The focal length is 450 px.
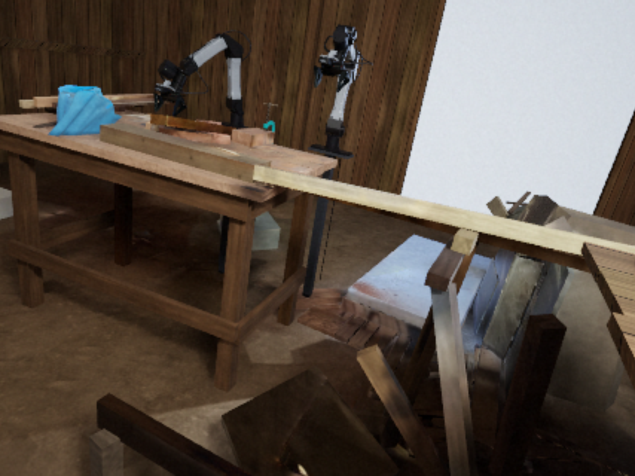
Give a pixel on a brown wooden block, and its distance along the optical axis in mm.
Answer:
(238, 137), 2068 mm

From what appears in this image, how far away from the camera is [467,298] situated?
8.464ft

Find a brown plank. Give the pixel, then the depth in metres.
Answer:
[165, 121], 1.787 metres

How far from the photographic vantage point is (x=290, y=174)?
56.76 inches

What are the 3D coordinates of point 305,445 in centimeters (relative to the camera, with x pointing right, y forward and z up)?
(-3.6, 136.5, -62.4)

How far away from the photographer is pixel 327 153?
2178 millimetres

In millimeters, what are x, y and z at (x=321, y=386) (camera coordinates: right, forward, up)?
(16, 1626, -530)

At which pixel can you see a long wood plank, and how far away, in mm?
(147, 143), 1622 mm

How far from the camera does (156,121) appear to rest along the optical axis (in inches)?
71.18

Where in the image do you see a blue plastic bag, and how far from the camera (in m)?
(84,115), 1.695 m

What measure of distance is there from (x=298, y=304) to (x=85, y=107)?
1376 mm

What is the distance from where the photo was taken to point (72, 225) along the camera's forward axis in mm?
2266

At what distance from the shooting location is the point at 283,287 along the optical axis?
200.6 centimetres

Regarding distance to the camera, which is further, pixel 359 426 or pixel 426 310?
pixel 426 310

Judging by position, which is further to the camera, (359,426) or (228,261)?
(228,261)

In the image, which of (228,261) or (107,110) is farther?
(107,110)

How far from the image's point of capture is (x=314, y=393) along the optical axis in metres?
1.58

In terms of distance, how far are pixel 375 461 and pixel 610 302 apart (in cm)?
85.1

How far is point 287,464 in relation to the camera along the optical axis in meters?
1.29

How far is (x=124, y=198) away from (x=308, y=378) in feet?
4.87

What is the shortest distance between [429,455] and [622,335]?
29.93 inches
